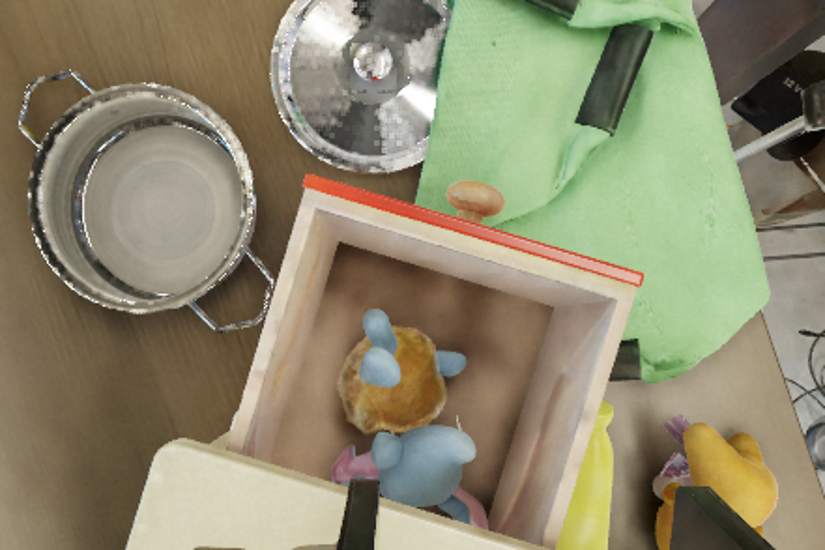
In a straight line, how far is the spot at (665, 541) from the fingertips, in centimeters? Digits only. 15.2
How far forward, along the gripper's axis, is the silver pot at (171, 165) from the tips of the jaws, in centimeters? Digits only. 16.4
How much approach distance remains between the fingertips and the plush toy at (414, 388), in centimeters? Digits only. 9.6
